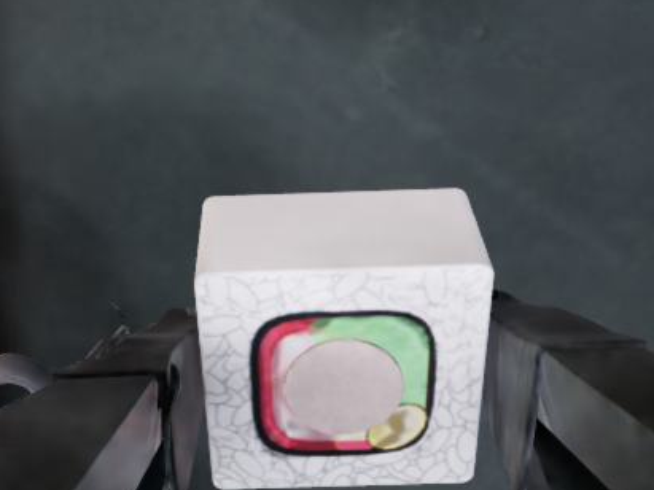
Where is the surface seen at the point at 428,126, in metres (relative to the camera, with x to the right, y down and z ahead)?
(0.021, -0.025, 0.212)

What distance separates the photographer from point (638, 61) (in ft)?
0.679

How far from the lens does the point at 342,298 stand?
0.125 meters

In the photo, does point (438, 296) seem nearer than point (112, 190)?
Yes

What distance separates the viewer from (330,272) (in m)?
0.123

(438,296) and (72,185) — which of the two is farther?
(72,185)

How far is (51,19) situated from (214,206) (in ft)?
0.266

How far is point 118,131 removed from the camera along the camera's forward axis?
21.0 centimetres

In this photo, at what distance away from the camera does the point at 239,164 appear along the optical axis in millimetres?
215

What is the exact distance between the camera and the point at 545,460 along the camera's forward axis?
0.403 feet

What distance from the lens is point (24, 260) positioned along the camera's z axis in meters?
0.225

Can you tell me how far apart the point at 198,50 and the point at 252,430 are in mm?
94

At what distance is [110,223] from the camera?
22.1 centimetres

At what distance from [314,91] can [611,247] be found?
0.077 metres

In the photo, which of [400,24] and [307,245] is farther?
[400,24]

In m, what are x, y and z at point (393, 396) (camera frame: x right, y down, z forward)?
(0.009, 0.020, 0.132)

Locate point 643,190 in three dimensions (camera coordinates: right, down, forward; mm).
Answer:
(68, -12, 222)

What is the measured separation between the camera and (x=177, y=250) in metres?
0.226

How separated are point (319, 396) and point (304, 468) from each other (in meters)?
0.013

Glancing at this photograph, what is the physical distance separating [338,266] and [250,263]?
0.011 meters

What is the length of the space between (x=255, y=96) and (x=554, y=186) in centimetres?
6.8
